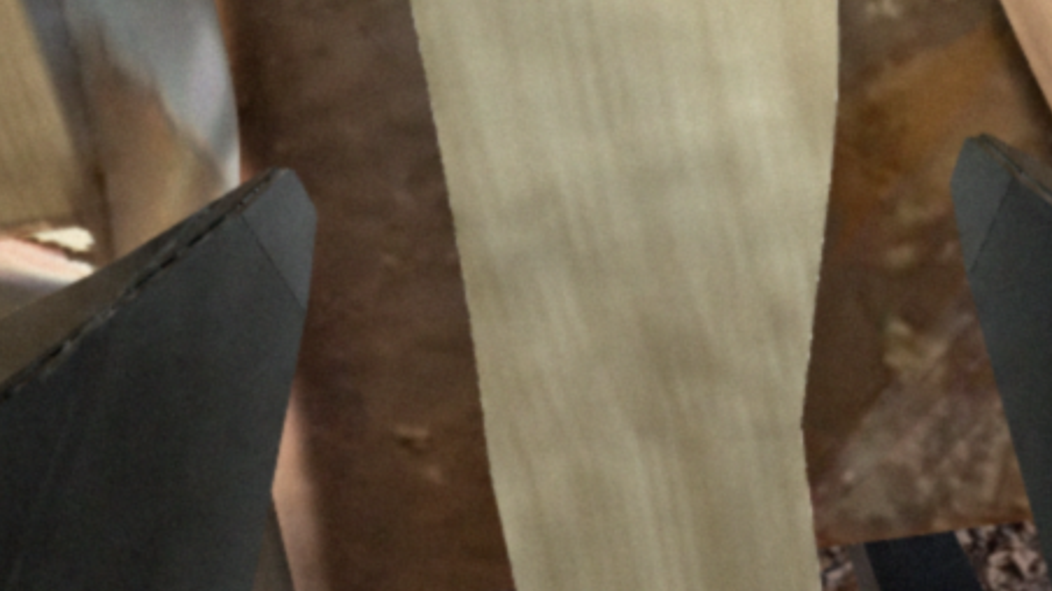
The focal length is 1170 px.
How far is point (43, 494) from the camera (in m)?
0.088
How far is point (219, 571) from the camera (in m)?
0.120
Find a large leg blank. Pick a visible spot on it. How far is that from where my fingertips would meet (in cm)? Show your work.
Where the fingertips would meet: pixel (628, 140), depth ~ 14.5 cm
Large leg blank: pixel (622, 461), depth ~ 20.4 cm
Forward = object depth - fingertip depth = 20.4 - 14.5 = 5.9 cm
Right of the fingertips ~ -0.4 cm
Down from the fingertips ~ 5.5 cm
Distance = sqrt(forward**2 + right**2 + down**2) = sqrt(5.9**2 + (-0.4)**2 + 5.5**2) = 8.1 cm
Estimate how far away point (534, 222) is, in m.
0.181
